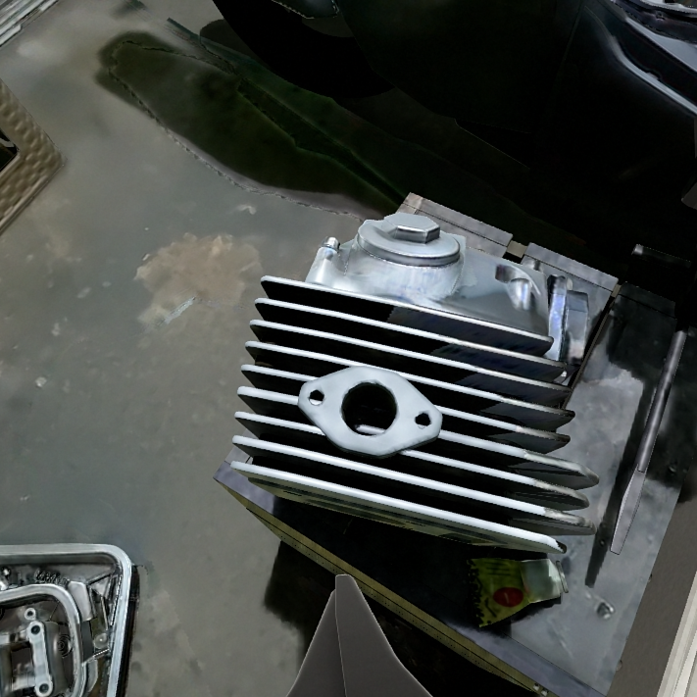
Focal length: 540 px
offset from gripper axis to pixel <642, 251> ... 210 mm right, 32 mm up
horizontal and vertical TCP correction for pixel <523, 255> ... 160 mm right, 18 mm up
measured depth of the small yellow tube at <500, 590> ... 318 mm
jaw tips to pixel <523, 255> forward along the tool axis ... 347 mm
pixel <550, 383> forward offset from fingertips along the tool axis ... 129 mm
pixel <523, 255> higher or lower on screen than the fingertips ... Higher
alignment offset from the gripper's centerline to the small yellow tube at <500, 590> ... 102 mm right, 151 mm down
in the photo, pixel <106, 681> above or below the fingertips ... Below
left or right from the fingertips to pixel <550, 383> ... Right
